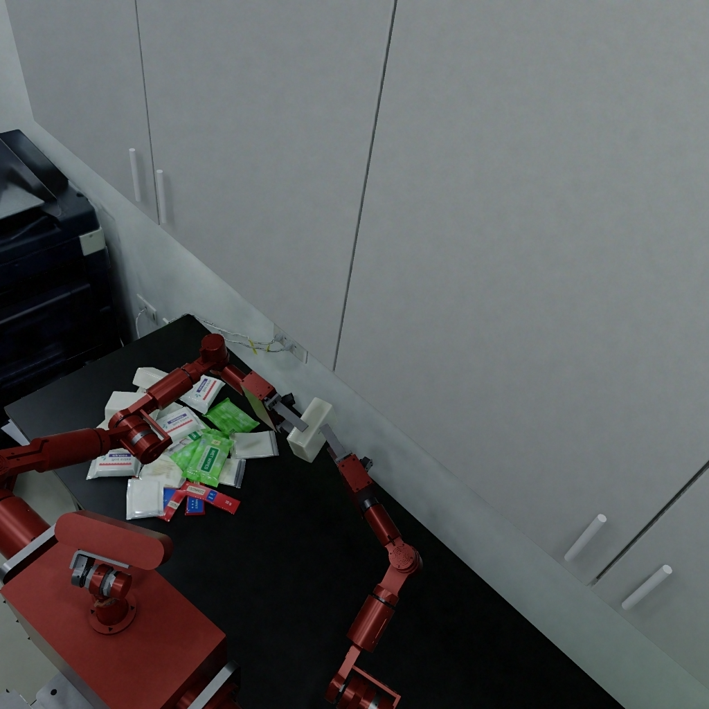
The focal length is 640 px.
[INFO] which nearer the white flat packet located at (245, 442) or pixel (178, 87): pixel (178, 87)
[INFO] which nearer pixel (695, 525) or the green wipes pack located at (208, 473): pixel (695, 525)
[INFO] which nearer pixel (524, 392) or pixel (124, 232): pixel (524, 392)
[INFO] which nearer pixel (611, 559) or pixel (13, 534): pixel (611, 559)
[INFO] pixel (606, 443) depth (cm): 67.1
